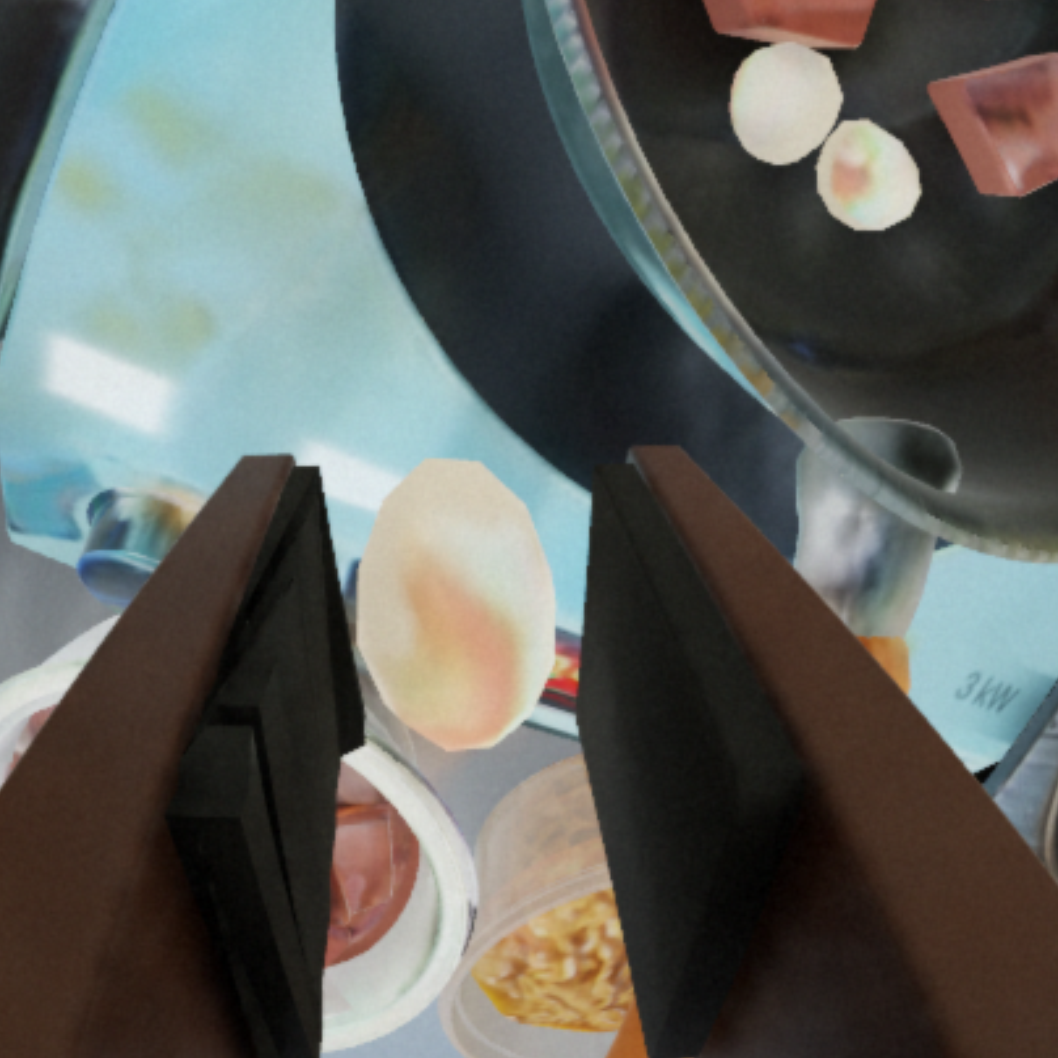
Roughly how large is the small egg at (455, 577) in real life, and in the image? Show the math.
Real size ≈ 2.6 cm
Edge pixels: (455, 461), (455, 748)
Size in the image = 748 - 461 = 287 px
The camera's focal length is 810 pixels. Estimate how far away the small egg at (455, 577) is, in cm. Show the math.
Depth = focal length · real size / size in the image = 810 · 2.6 / 287 = 7.3 cm
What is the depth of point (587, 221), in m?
0.16
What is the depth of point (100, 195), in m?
0.15
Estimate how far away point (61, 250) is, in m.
0.16
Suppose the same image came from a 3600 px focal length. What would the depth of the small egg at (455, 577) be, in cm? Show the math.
Depth = focal length · real size / size in the image = 3600 · 2.6 / 287 = 32.6 cm
